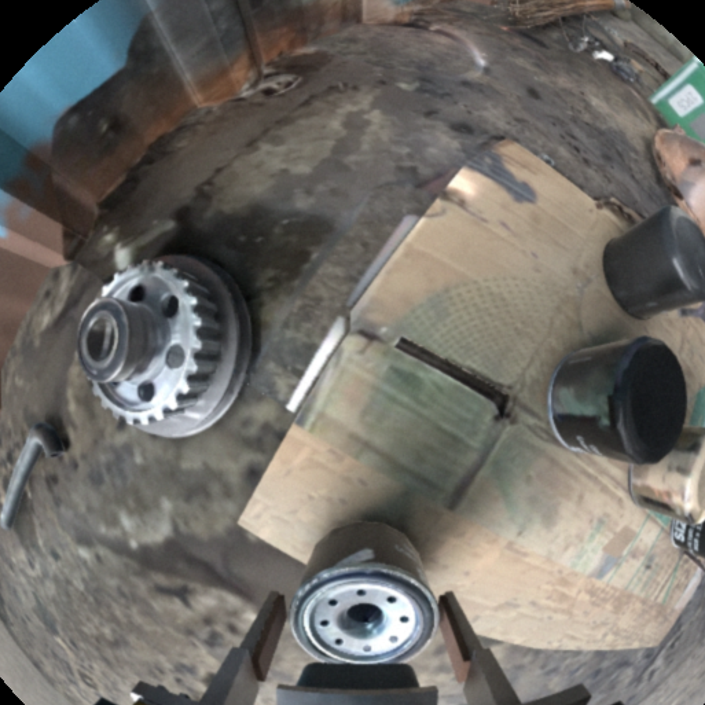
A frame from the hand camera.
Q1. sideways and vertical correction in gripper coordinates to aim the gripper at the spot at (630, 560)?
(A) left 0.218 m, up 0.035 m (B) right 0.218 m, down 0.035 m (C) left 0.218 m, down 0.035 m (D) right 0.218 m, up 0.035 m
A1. (B)

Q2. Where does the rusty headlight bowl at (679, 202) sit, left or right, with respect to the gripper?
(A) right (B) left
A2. (A)

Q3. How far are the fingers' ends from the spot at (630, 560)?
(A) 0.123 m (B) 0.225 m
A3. (B)

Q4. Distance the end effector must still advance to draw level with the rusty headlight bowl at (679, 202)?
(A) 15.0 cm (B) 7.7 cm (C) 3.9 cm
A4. (C)

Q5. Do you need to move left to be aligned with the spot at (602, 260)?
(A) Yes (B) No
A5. (B)

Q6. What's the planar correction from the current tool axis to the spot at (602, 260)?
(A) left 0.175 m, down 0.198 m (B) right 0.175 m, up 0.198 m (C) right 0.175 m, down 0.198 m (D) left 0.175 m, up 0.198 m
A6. (B)

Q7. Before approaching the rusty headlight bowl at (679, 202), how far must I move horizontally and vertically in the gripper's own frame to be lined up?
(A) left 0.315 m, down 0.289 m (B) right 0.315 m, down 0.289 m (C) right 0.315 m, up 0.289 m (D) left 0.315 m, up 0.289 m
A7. (C)

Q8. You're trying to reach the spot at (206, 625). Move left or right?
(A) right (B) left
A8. (B)

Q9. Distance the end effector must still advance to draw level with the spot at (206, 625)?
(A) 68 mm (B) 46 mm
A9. (B)

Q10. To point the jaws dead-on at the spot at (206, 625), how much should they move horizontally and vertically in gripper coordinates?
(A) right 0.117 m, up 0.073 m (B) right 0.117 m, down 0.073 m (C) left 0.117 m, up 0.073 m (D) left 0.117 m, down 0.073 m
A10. (D)

